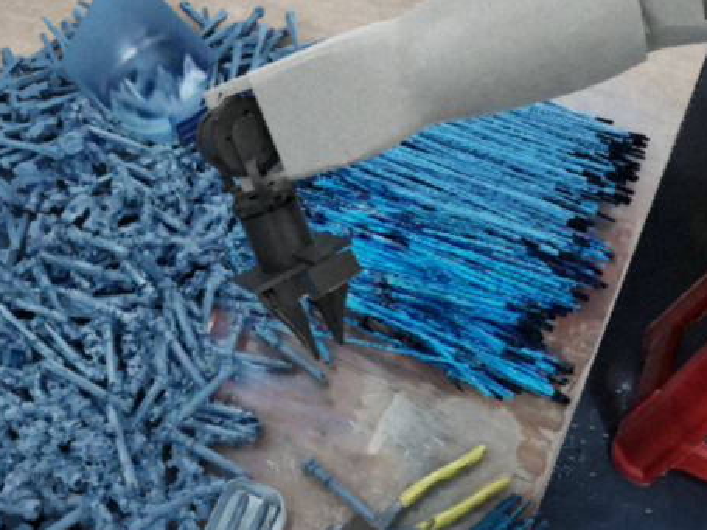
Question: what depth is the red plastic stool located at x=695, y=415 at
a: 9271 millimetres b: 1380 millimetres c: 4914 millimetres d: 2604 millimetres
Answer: b

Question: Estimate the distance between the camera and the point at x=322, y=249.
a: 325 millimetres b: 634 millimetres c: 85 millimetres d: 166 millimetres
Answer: b

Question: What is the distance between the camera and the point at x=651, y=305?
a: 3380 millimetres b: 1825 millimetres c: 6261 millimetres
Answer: b

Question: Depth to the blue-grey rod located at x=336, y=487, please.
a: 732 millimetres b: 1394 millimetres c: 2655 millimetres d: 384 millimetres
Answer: a

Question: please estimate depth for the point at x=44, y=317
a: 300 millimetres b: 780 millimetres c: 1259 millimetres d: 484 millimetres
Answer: b

